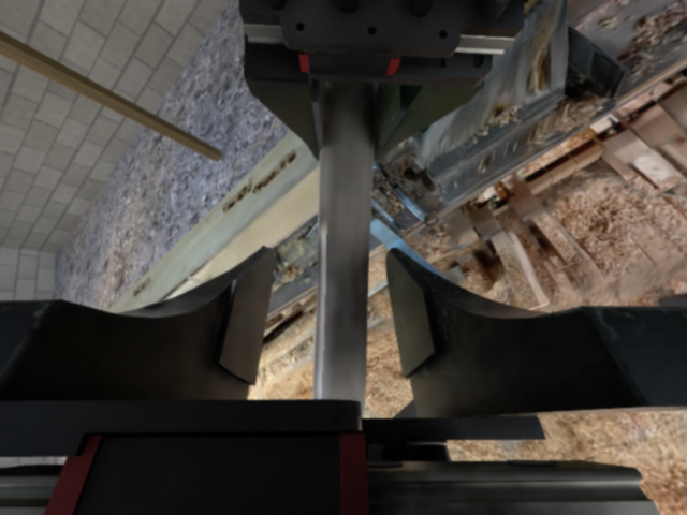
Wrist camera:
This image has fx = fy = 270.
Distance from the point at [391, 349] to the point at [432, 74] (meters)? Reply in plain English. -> Roughly 1.107 m.
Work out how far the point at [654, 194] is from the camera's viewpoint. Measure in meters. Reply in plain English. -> About 0.686 m.
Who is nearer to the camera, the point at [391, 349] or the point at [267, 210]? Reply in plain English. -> I'd say the point at [267, 210].
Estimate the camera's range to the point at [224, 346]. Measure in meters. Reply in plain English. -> Roughly 0.084 m.
